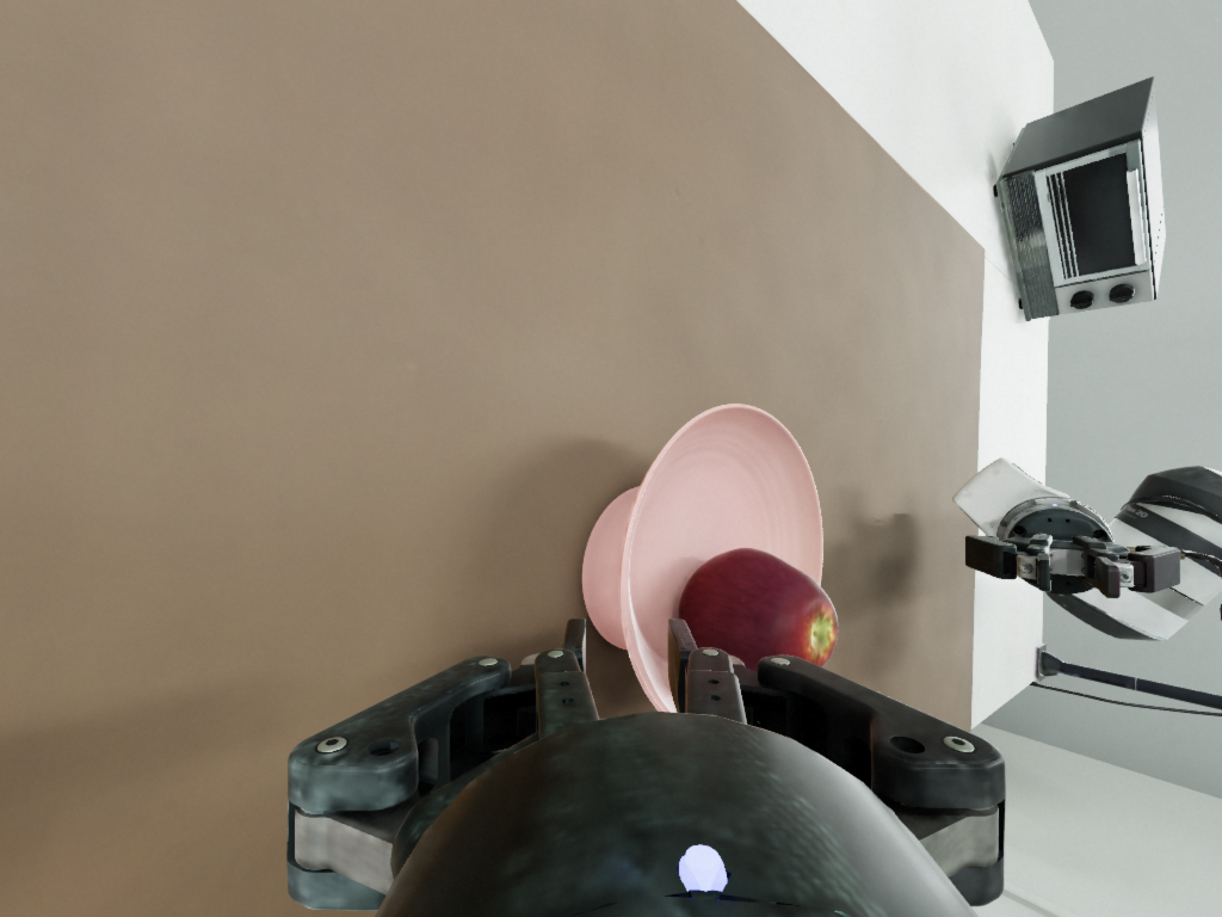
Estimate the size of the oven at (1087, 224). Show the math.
Actual span: about 35.7 cm
Edges: (1069, 107), (1101, 309)
Apparent span = sqrt((1101 - 1069)^2 + (309 - 107)^2) = 205 px
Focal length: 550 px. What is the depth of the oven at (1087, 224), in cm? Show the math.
Depth = focal length * actual span / apparent span = 550 * 35.7 / 205 = 95.8 cm
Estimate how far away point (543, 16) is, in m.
0.345
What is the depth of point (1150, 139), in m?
0.878
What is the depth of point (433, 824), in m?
0.067
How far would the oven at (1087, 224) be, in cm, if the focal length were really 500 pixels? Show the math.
Depth = focal length * actual span / apparent span = 500 * 35.7 / 205 = 87.1 cm
